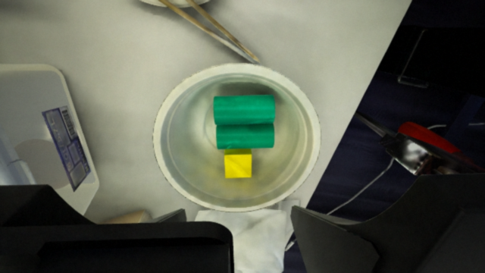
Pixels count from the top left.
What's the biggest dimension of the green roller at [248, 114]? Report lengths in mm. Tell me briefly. Lengthwise, the green roller at [248, 114] comes in at around 59mm.
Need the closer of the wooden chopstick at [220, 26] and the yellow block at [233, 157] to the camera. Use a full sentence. Of the wooden chopstick at [220, 26] and the yellow block at [233, 157], the one in front from the camera's view is the wooden chopstick.
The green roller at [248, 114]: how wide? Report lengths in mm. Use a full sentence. A gripper closing on the green roller at [248, 114] needs an opening of about 28mm.
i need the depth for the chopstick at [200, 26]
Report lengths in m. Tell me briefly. The chopstick at [200, 26] lies at roughly 0.197m from the camera.
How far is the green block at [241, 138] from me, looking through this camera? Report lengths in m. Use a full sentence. The green block at [241, 138] appears at a camera distance of 0.228m.
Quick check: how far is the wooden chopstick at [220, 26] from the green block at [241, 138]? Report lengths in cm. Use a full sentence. Measured point to point, the wooden chopstick at [220, 26] and the green block at [241, 138] are 10.5cm apart.
